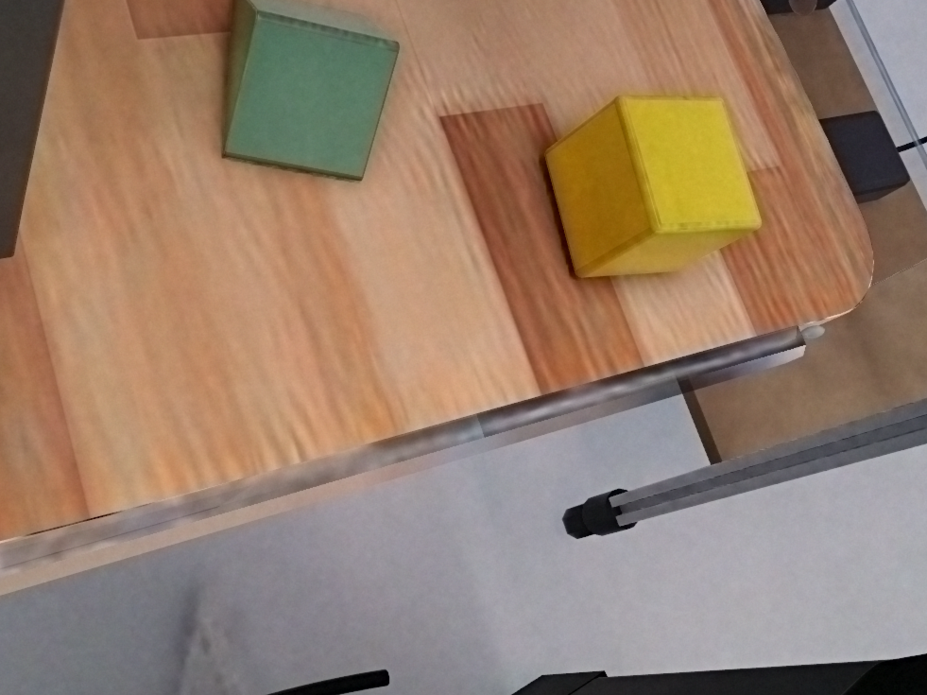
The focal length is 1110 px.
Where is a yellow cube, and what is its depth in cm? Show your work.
Location: (616, 207)
Edges: (557, 206), (741, 158)
Span in the image = √((741 − 557)² + (206 − 158)²) = 190 px
Actual span ≈ 3.8 cm
Distance = focal length × actual span ÷ span in the image = 1110 × 3.8 ÷ 190 = 22.2 cm
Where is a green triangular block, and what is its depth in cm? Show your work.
Location: (306, 75)
Edges: (228, 70), (385, 98)
Span in the image = √((385 − 228)² + (98 − 70)²) = 159 px
Actual span ≈ 3.1 cm
Distance = focal length × actual span ÷ span in the image = 1110 × 3.1 ÷ 159 = 21.6 cm
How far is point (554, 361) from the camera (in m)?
0.226
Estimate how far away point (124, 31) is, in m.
0.218
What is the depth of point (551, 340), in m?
0.228
